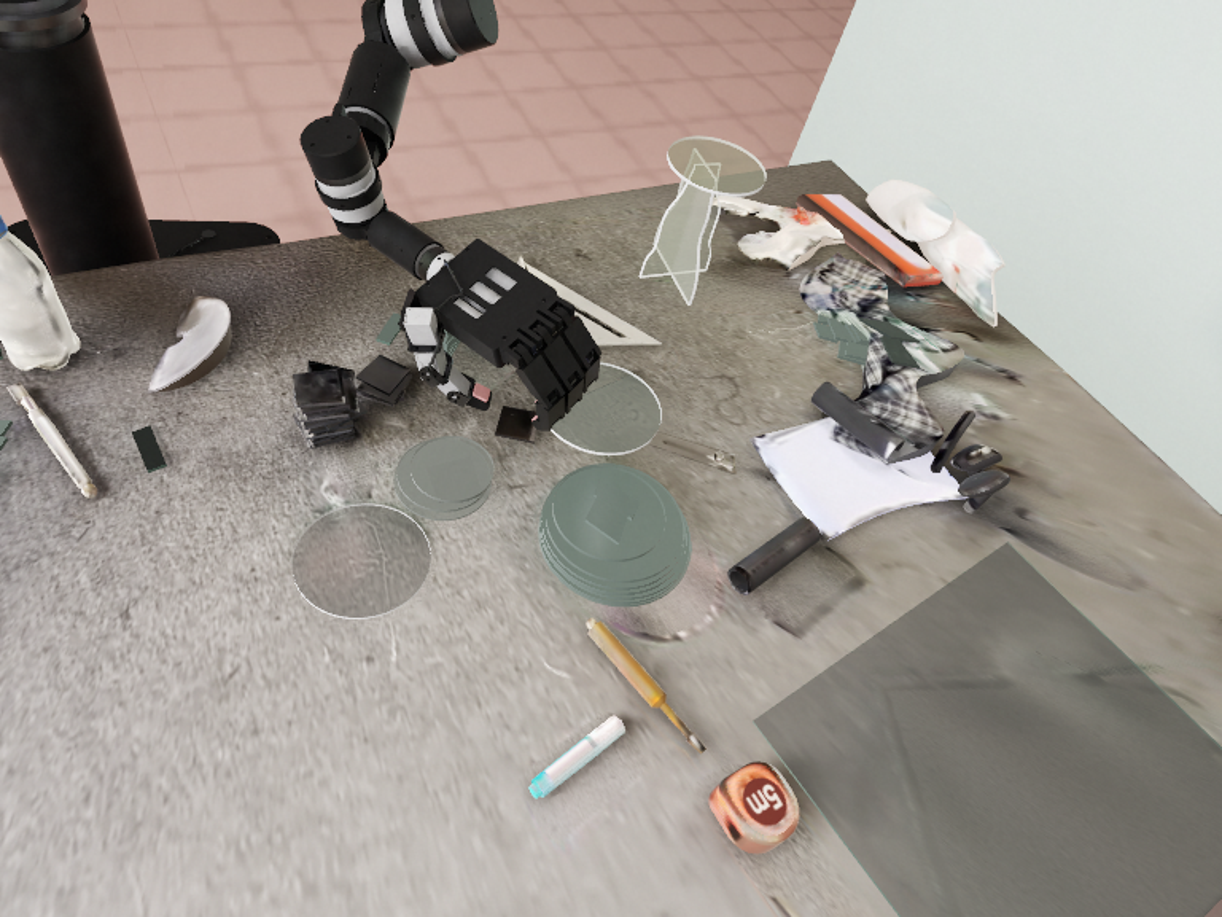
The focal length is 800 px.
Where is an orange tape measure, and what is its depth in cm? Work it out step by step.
Location: (767, 809)
Endpoints: (724, 829), (788, 786)
Span in the image = sqrt((788 - 724)^2 + (829 - 786)^2) = 77 px
Actual span ≈ 7.5 cm
Distance from the camera = focal length * actual span / span in the image = 800 * 7.5 / 77 = 77.9 cm
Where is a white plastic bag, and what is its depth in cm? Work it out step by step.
Location: (920, 215)
Endpoints: (886, 181), (994, 289)
Span in the image = sqrt((994 - 886)^2 + (289 - 181)^2) = 153 px
Actual span ≈ 28.0 cm
Distance from the camera = focal length * actual span / span in the image = 800 * 28.0 / 153 = 146.4 cm
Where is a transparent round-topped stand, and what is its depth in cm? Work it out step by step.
Location: (700, 166)
Endpoints: (654, 276), (730, 142)
Span in the image = sqrt((730 - 654)^2 + (276 - 142)^2) = 154 px
Actual span ≈ 23.3 cm
Distance from the camera = focal length * actual span / span in the image = 800 * 23.3 / 154 = 121.0 cm
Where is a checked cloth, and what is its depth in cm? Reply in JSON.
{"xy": [853, 293], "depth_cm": 135.2}
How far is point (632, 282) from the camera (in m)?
1.29
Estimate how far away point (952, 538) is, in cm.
107.3
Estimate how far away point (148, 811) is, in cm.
69.2
